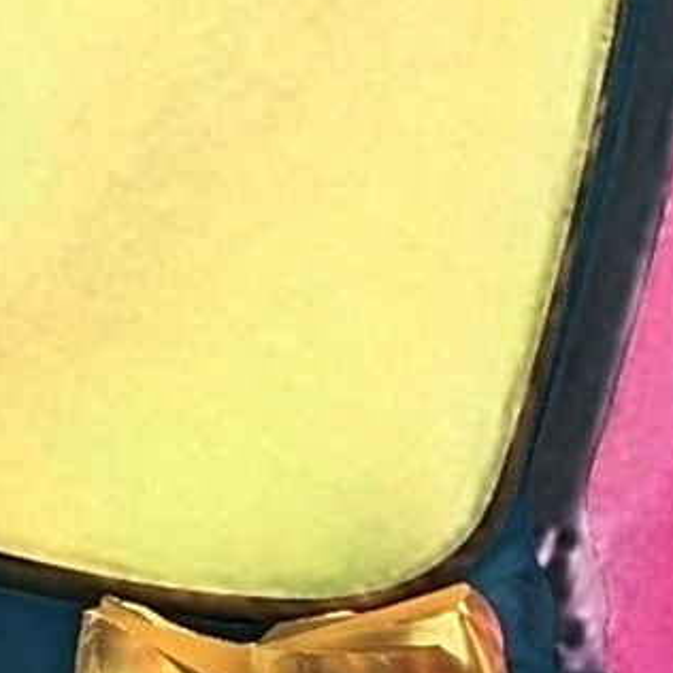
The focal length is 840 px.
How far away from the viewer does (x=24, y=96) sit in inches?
5.91

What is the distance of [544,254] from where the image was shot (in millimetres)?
154

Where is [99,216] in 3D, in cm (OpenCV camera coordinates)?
(-4.4, -2.3, 15.2)

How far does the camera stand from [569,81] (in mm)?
151

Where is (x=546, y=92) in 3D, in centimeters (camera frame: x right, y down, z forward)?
(3.9, -4.7, 15.2)

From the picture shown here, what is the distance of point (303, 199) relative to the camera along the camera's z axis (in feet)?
0.501

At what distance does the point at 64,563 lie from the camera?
15.8cm

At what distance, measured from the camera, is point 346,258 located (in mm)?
154

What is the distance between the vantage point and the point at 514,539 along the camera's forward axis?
0.532ft

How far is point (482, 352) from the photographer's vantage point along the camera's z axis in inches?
6.13

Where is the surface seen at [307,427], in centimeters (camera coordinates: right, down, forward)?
(-0.5, 1.7, 15.7)

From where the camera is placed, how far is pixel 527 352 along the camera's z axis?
0.511 ft

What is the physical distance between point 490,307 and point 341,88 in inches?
1.94
